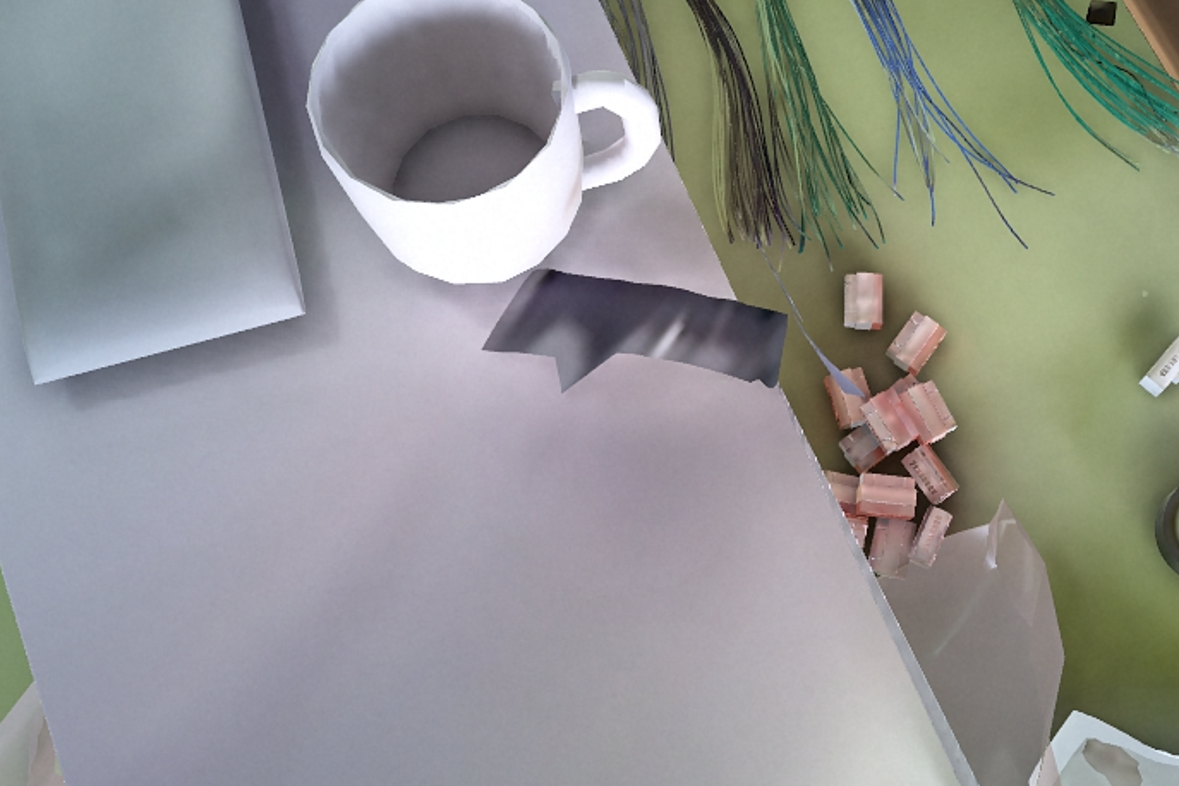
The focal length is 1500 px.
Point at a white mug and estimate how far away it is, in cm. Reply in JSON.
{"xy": [469, 122], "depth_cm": 51.0}
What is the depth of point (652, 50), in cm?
92.1
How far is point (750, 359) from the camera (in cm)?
49.2
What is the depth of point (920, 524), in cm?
84.2
